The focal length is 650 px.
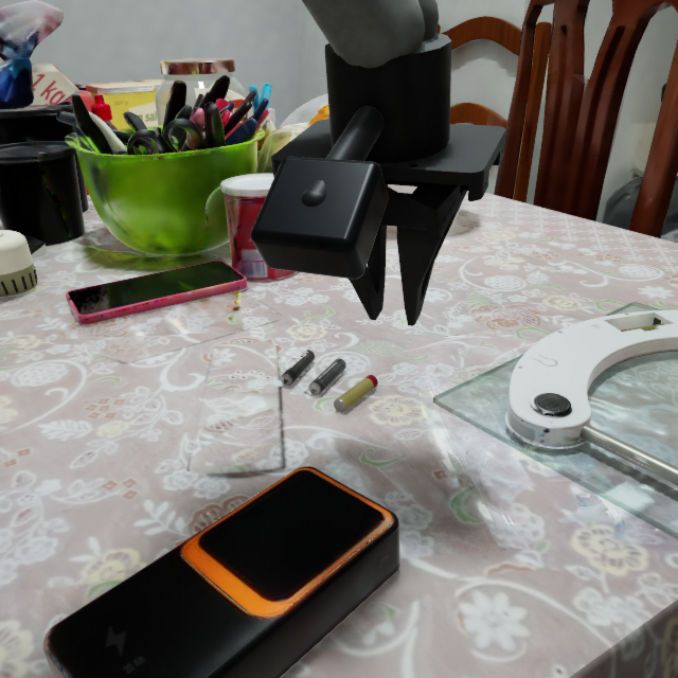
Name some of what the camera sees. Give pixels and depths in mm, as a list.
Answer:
- gold battery (349,396): 456 mm
- phone (152,289): 648 mm
- chair (582,102): 970 mm

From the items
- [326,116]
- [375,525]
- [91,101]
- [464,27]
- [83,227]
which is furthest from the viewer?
[464,27]

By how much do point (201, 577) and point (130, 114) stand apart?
0.701 metres

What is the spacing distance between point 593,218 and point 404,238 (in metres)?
0.787

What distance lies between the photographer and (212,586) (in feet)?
0.908

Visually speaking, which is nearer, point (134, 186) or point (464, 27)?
point (134, 186)

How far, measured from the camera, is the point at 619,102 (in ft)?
3.017

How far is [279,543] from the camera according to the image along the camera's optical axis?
0.976 feet

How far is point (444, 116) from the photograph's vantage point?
11.64 inches

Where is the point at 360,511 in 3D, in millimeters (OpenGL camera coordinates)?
(11, -84, -317)

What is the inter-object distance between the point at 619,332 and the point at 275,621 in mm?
375

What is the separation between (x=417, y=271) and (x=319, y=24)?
4.73 inches

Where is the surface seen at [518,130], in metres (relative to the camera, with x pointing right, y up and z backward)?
(0.314, 0.364, -1.138)

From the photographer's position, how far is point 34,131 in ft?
2.877

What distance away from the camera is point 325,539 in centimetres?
29.9

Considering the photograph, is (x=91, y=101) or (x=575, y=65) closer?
(x=575, y=65)

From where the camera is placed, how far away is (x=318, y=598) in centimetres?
27.5

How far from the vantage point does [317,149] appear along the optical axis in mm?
317
